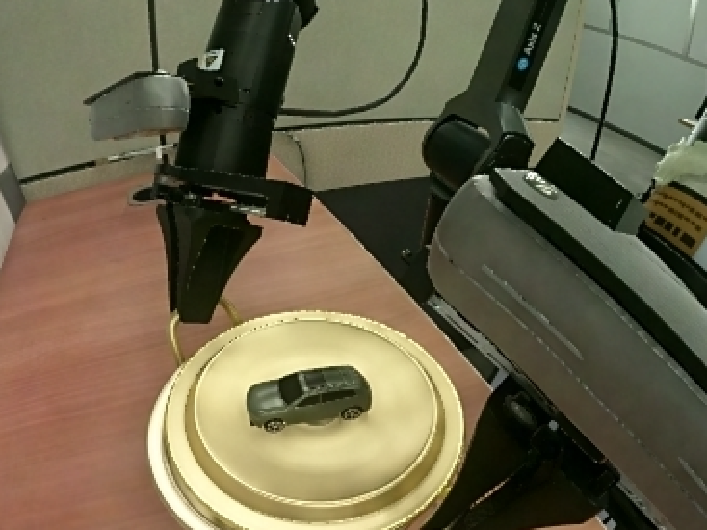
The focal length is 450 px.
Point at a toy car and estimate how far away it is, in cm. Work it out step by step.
Location: (334, 386)
Edge pixels: (247, 408), (369, 387)
Span in pixels = √((369 − 247)² + (408 − 387)²) = 124 px
Actual span ≈ 6.5 cm
Distance = focal length × actual span ÷ span in pixels = 450 × 6.5 ÷ 124 = 23.6 cm
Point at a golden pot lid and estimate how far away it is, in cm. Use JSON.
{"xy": [222, 467], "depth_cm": 20.2}
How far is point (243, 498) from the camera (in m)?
0.195
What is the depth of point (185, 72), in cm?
18.8
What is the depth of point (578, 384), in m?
0.072
